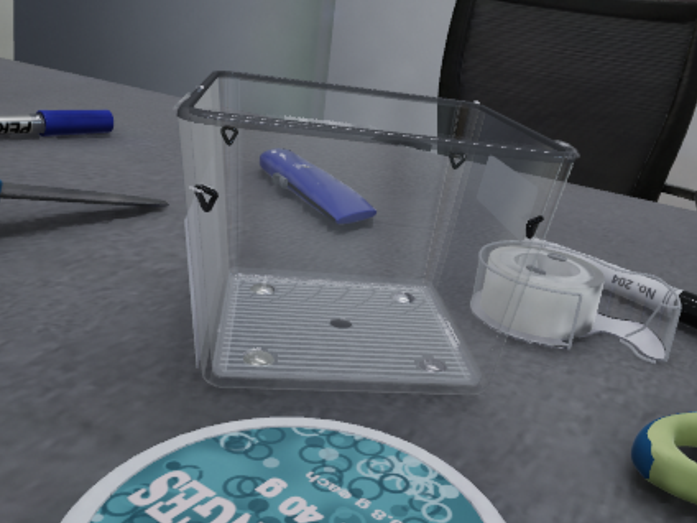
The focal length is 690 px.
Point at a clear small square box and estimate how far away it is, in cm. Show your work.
Position in the image: (304, 265)
Edges: (184, 227), (543, 240)
Apparent span = sqrt((543 - 184)**2 + (240 - 227)**2) = 359 px
Real span ~ 9.1 cm
Distance from the camera = focal length * real span / apparent span = 690 * 9.1 / 359 = 17.5 cm
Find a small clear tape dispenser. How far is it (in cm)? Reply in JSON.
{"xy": [595, 300], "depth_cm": 25.8}
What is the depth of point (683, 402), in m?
0.22
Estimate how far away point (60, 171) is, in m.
0.38
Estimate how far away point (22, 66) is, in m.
0.74
